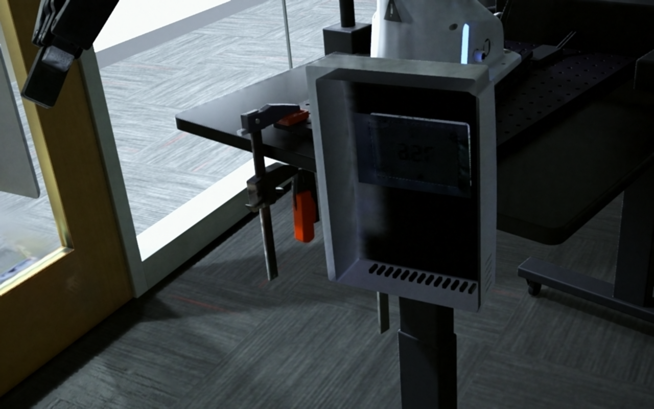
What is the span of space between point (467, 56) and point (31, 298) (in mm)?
1430

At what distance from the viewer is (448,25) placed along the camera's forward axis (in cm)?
93.1

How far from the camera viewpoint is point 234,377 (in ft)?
6.294

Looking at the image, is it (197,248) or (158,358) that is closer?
(158,358)

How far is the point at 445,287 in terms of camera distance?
38.6 cm

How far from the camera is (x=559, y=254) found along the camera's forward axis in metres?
2.299

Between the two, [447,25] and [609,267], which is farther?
[609,267]

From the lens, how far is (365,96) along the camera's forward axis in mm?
373

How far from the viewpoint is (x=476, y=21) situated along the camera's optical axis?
961mm

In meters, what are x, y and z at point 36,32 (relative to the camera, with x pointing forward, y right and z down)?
(0.562, -0.211, -0.125)

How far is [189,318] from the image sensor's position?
216.9 cm

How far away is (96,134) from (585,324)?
1370mm

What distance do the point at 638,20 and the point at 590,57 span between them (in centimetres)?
8.2

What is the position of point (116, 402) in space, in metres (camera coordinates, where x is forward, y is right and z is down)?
(1.874, -0.511, 0.478)

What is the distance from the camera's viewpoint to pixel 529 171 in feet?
2.774

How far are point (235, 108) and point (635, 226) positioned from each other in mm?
1111

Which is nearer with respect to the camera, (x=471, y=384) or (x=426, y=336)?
(x=426, y=336)
